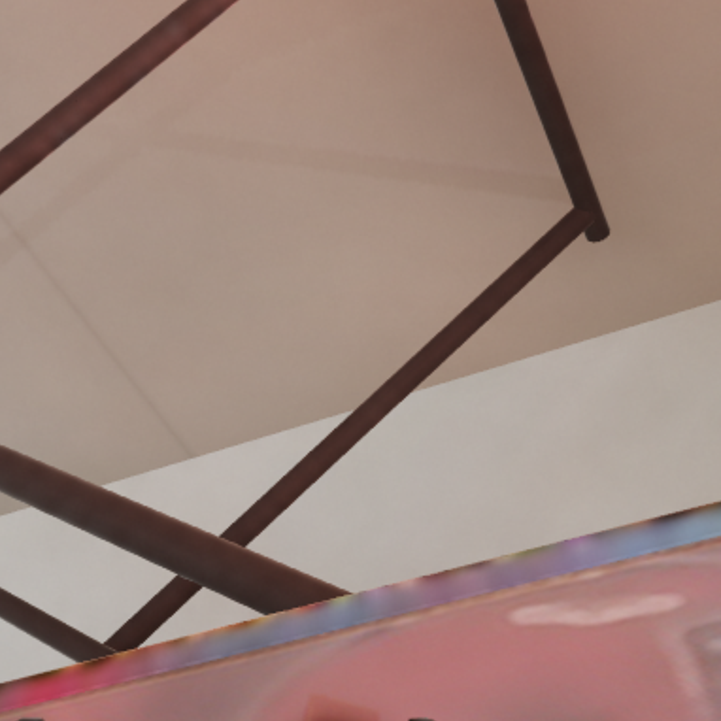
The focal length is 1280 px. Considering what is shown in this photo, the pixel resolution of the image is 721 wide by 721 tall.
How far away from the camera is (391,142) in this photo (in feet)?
3.549

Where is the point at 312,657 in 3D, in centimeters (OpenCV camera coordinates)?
(-1.0, 6.2, 27.0)

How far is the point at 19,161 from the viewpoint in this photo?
0.780 metres

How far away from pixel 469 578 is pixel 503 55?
32.47 inches

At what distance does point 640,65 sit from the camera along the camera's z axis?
1.037m

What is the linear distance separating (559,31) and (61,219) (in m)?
0.460

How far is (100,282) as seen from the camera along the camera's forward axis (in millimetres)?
1183

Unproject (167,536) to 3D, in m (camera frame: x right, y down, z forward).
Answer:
(-0.082, 0.075, 0.542)

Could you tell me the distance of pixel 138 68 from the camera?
802 millimetres

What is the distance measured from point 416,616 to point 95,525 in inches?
13.26

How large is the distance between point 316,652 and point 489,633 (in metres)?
0.036

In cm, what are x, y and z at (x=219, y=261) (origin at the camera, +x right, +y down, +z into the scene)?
(-13.0, -9.1, 117.0)

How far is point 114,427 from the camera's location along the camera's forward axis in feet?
4.357

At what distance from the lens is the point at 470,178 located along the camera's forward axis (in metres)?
1.112

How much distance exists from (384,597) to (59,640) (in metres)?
0.784

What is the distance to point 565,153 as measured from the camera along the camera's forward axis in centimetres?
106.9

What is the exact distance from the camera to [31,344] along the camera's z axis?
123.8 cm
